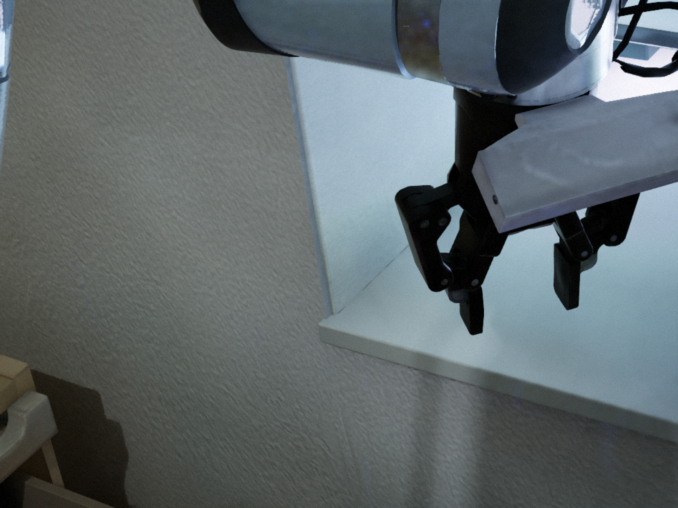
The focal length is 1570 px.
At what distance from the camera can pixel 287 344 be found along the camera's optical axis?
1162mm

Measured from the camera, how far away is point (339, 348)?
112.7 centimetres

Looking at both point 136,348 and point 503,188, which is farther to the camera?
point 136,348

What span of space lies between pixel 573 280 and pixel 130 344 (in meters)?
0.50

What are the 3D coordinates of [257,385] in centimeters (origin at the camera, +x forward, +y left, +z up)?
(121.1, 6.2, -10.2)

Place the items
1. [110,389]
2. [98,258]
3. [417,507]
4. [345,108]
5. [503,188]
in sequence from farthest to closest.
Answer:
[110,389] > [98,258] > [417,507] > [345,108] > [503,188]

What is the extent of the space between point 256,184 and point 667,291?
0.967 feet

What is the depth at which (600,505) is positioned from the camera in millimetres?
1067

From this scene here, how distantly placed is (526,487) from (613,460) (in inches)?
3.25

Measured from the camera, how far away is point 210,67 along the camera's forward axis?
1.06 m

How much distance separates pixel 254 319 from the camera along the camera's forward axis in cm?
117.1

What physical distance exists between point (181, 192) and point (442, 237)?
0.20m

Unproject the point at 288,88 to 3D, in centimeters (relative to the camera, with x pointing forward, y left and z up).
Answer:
(102.4, 3.3, 10.8)

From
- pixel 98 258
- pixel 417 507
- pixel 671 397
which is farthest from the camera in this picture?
pixel 98 258

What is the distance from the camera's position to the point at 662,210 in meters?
1.18

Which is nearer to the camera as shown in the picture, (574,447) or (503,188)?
(503,188)

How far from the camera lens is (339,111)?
3.520 feet

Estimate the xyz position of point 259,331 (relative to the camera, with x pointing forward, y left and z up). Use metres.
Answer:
(1.175, 0.060, -0.058)

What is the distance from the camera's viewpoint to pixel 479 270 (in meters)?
0.87

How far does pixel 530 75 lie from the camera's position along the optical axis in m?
0.66

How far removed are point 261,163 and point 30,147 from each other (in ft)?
0.80

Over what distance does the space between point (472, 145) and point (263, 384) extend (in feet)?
1.44

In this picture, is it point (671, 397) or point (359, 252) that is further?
point (359, 252)
